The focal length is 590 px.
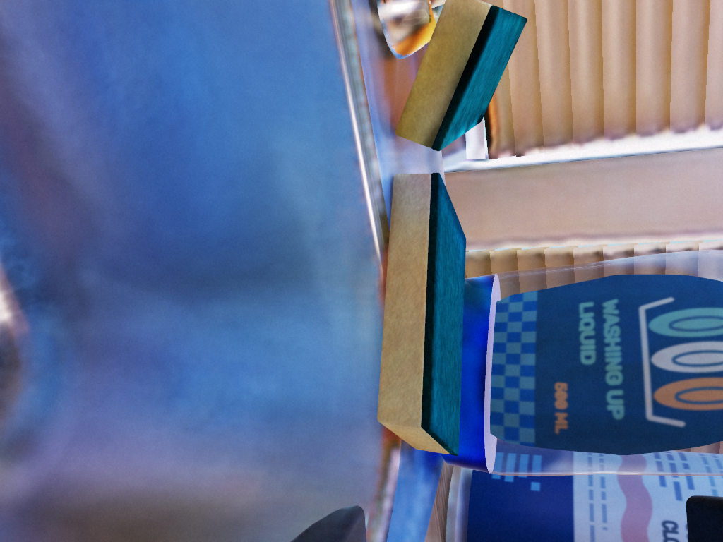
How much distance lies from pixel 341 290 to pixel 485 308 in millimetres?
79

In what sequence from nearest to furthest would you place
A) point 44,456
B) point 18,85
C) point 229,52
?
point 229,52 < point 18,85 < point 44,456

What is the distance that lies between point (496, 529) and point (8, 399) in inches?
9.70

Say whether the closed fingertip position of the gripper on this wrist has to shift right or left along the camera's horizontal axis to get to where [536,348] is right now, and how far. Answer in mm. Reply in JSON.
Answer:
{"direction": "right", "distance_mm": 38}

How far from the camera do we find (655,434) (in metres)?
0.235

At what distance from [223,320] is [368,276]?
0.069 metres

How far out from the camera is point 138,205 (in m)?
0.241

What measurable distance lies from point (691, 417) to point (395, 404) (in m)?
0.123

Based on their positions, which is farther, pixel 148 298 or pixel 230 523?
pixel 148 298

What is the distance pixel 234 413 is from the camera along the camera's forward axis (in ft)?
0.816

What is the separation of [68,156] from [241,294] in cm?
8.9

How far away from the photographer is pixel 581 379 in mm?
249

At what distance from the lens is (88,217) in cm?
24.9

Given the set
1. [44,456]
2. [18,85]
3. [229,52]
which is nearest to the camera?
[229,52]

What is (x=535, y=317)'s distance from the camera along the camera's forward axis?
26.6 centimetres

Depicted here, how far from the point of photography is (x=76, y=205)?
248mm

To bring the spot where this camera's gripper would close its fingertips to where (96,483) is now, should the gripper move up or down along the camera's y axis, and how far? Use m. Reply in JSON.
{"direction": "down", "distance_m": 0.026}

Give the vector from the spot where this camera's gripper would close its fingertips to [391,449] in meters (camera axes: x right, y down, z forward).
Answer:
(-0.028, 0.007, 0.086)

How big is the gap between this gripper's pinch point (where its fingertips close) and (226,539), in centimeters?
11.9

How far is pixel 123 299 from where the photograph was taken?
0.865 ft

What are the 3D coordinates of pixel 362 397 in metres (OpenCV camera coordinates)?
(0.000, 0.051, 0.237)

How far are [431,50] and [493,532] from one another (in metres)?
0.238

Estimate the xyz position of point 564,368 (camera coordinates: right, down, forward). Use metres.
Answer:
(0.088, 0.042, 0.253)

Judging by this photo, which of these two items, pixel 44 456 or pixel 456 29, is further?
pixel 44 456

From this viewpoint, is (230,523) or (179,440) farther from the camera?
(179,440)

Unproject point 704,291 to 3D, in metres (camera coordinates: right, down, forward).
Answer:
(0.144, 0.009, 0.246)

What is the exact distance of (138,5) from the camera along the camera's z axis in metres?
0.206
